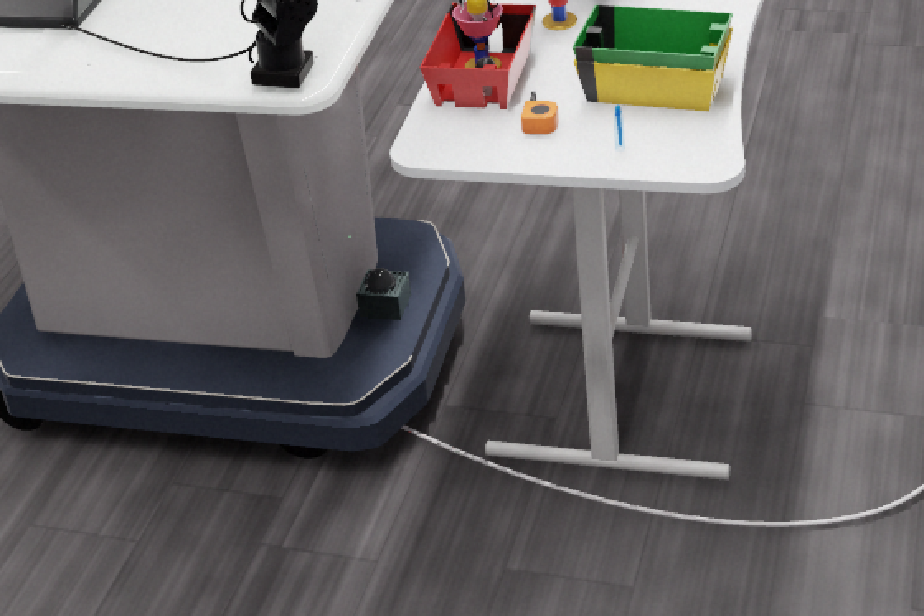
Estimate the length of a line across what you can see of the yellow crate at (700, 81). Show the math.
Actual size ≈ 18.7 cm
Edges: (585, 96), (724, 68)
Size in the image = √((724 − 585)² + (96 − 68)²) = 142 px
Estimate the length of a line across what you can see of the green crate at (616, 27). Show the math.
Actual size ≈ 19.5 cm
Edges: (581, 32), (725, 41)
Size in the image = √((725 − 581)² + (41 − 32)²) = 144 px
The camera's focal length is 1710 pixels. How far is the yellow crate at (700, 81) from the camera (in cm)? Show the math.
Distance from the camera = focal length × actual size ÷ size in the image = 1710 × 18.7 ÷ 142 = 225.2 cm
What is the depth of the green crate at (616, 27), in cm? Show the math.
Distance from the camera = focal length × actual size ÷ size in the image = 1710 × 19.5 ÷ 144 = 231.6 cm
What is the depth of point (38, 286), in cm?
284.2
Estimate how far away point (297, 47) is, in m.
2.245
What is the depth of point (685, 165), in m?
2.157
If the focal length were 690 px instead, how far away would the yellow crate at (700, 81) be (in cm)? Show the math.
Distance from the camera = focal length × actual size ÷ size in the image = 690 × 18.7 ÷ 142 = 90.9 cm
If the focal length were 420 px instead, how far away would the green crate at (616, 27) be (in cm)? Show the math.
Distance from the camera = focal length × actual size ÷ size in the image = 420 × 19.5 ÷ 144 = 56.9 cm
